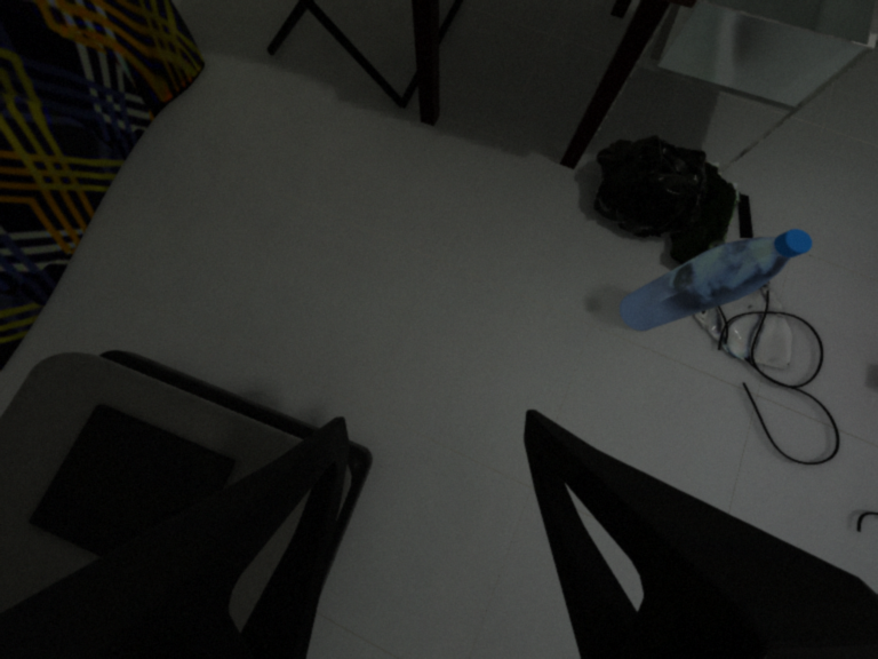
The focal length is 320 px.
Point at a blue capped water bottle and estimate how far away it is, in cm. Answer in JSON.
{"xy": [757, 266], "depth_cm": 38.6}
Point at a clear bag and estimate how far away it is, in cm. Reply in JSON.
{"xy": [749, 331], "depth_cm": 62.8}
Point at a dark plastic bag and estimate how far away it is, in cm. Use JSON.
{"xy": [632, 173], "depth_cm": 58.8}
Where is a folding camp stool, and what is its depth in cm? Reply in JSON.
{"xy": [375, 74], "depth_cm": 69.9}
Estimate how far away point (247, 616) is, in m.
0.366
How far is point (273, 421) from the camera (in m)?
0.501
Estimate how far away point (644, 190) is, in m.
0.591
